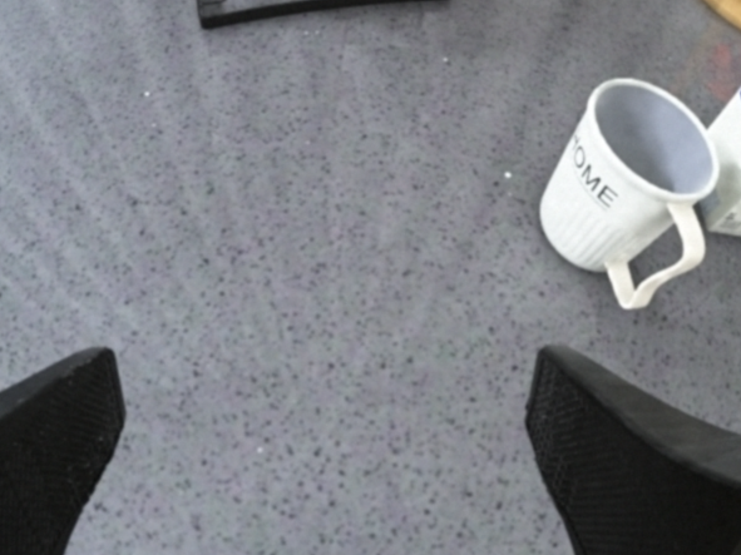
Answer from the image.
Prompt: Give the straight-line distance between the black wire cup rack seen at (364, 0) and the tool tip. I need it in mm.
Response: 394 millimeters.

Prompt: how should u move the fingers to reach the white cup seen at (620, 177) (side, height, depth)
I need it in mm.
Response: 140 millimeters to the right, 30 millimeters up, 136 millimeters forward.

Prompt: How far left or right of the fingertips is the surface at (75, 224)? I need it in mm.
Response: 171 millimeters to the left.

Prompt: Which side of the fingers is the surface at (291, 274) on, and how far over? I need it in mm.
Response: 26 millimeters to the left.

Prompt: Quick one: depth of the surface at (291, 274)? I need it in mm.
Response: 303 millimeters.

